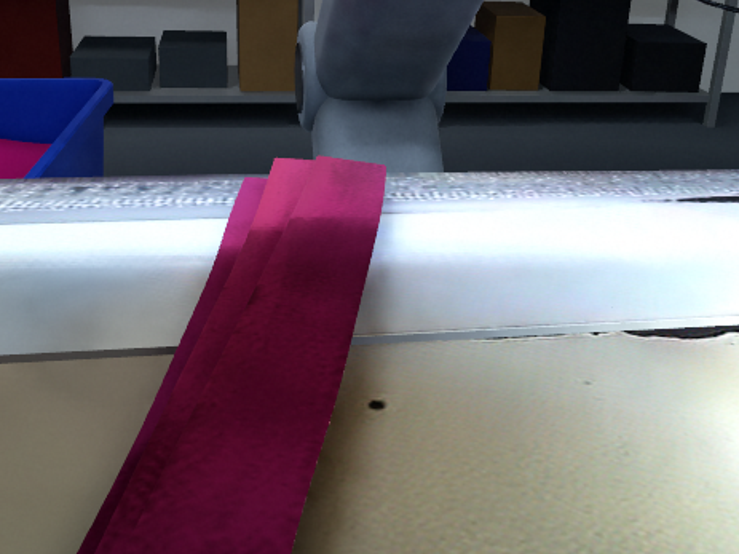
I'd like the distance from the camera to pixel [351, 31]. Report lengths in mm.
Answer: About 1006mm
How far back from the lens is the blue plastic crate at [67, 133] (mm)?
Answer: About 820mm
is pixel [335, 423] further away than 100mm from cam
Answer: Yes
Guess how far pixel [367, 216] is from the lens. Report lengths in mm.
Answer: About 260mm
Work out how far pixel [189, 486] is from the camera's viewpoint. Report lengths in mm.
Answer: About 152mm
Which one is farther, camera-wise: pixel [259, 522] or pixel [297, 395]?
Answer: Pixel [297, 395]
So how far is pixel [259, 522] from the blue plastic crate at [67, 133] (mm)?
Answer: About 740mm
